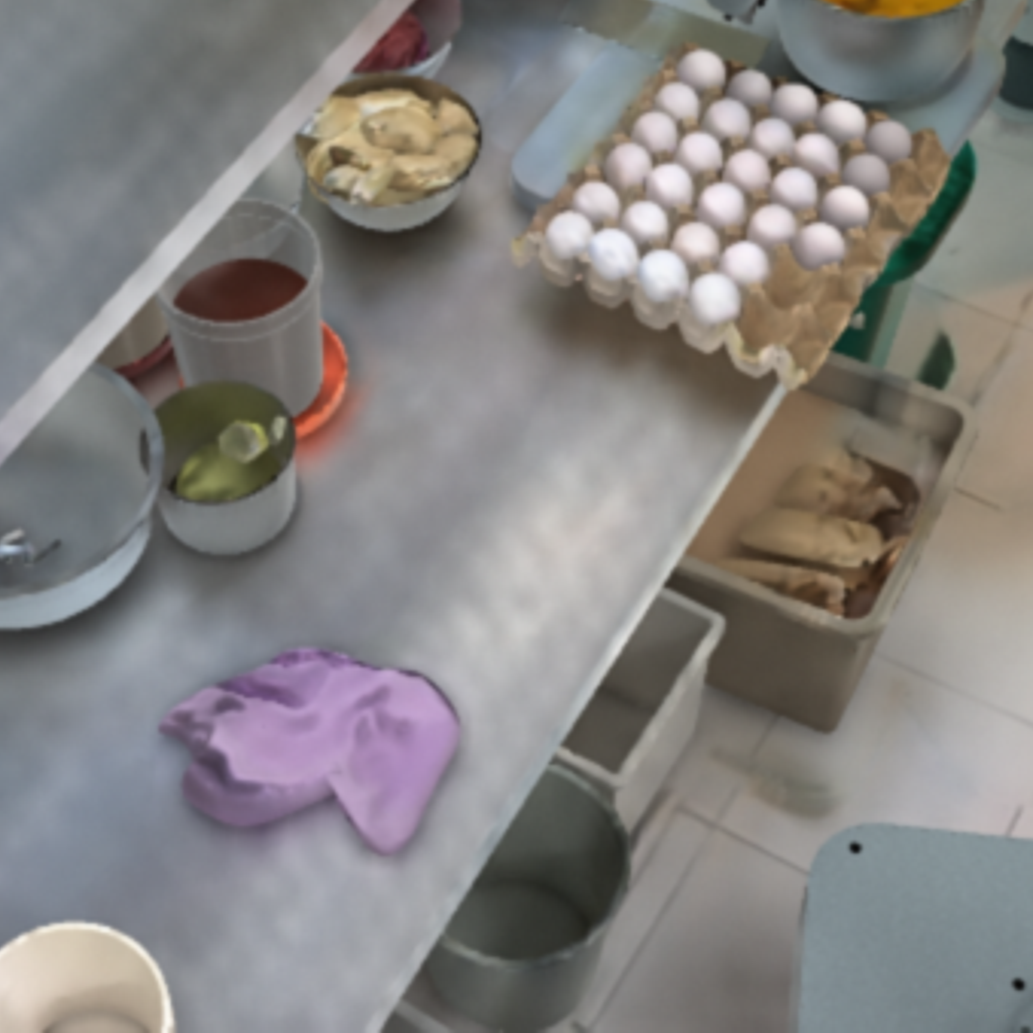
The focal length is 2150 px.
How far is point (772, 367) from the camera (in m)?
1.797
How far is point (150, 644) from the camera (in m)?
1.740
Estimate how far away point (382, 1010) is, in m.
1.556
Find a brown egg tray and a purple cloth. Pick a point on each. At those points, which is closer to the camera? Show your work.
Brown egg tray: at (790, 300), depth ≈ 186.4 cm
Purple cloth: at (333, 732), depth ≈ 165.4 cm
Compare the depths: 165.4 < 186.4
Closer: purple cloth
